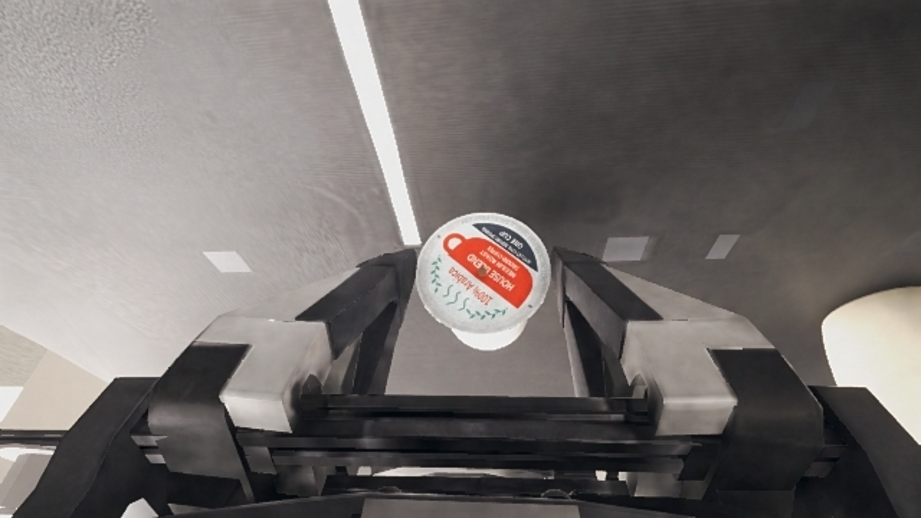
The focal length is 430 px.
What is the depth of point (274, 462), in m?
0.085
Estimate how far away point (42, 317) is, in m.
0.309
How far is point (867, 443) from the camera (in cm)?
7.2
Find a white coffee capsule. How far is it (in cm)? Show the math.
Pixel: (471, 253)
Endpoints: (443, 324), (525, 224)
Apparent span = √((525 - 443)² + (324 - 224)²) = 129 px
Real span ≈ 5.0 cm
Depth = focal length × real span / apparent span = 430 × 5.0 / 129 = 16.7 cm
